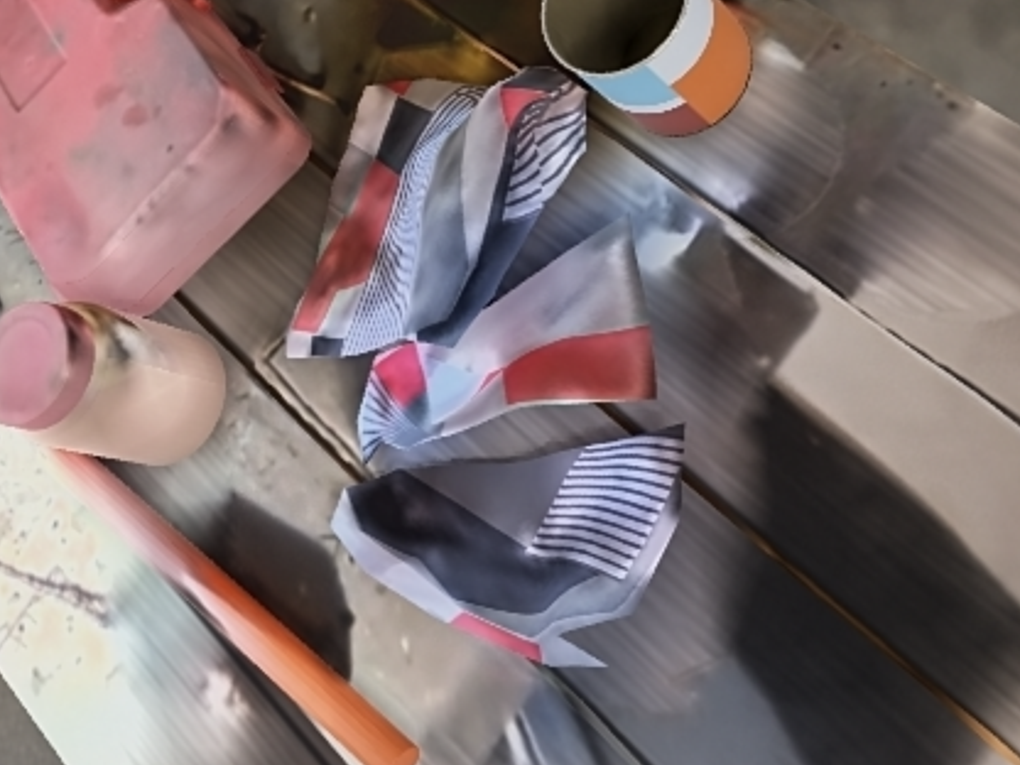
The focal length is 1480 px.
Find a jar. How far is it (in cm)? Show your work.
Pixel: (145, 415)
Edges: (108, 458), (149, 321)
Size in the image = √((149 − 108)² + (458 − 321)²) = 143 px
Real size ≈ 10.7 cm
Distance = focal length × real size / size in the image = 1480 × 10.7 / 143 = 110.7 cm
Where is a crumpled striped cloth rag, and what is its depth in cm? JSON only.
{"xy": [415, 190], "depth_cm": 109.4}
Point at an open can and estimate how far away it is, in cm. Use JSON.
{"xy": [594, 28], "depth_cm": 104.1}
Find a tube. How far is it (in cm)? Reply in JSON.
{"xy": [256, 638], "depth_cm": 105.2}
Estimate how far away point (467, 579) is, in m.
1.000
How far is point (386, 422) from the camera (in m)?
1.038
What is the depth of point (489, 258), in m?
1.006
